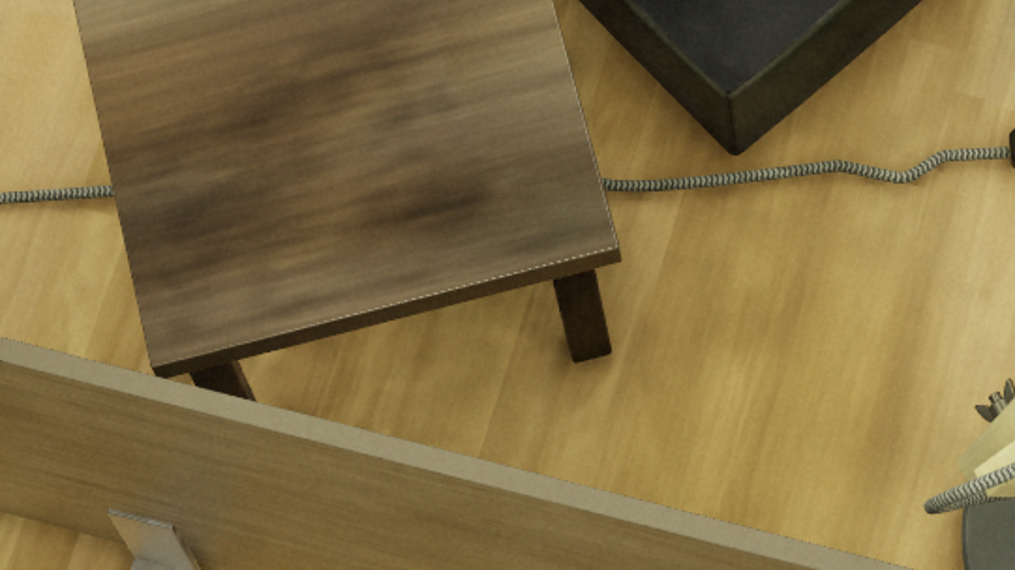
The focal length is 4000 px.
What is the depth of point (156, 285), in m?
1.67
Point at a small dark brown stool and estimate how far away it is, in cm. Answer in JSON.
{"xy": [299, 117], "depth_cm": 170.1}
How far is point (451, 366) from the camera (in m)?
1.81
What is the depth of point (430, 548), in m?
1.61
